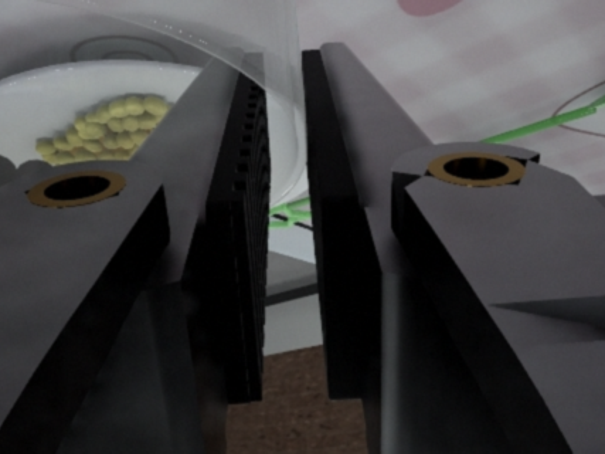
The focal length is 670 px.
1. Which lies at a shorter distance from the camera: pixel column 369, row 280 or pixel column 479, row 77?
pixel column 369, row 280
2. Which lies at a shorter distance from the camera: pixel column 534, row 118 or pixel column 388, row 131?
pixel column 388, row 131
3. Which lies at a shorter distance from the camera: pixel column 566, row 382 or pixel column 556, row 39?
pixel column 566, row 382
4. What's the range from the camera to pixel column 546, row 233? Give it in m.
0.034 meters
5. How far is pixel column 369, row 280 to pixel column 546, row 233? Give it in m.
0.017 meters
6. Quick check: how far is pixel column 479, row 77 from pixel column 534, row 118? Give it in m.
0.051 meters
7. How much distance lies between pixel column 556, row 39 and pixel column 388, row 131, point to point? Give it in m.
0.211 meters
